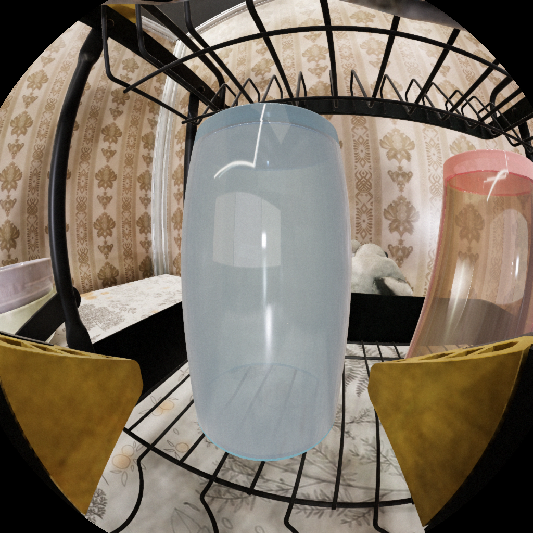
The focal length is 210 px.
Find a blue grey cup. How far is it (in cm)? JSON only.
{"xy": [270, 334], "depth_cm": 6.0}
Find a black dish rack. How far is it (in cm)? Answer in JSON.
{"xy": [150, 335], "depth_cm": 11.7}
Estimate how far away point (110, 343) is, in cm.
8.7
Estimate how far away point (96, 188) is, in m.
0.415
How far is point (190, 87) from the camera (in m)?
0.073
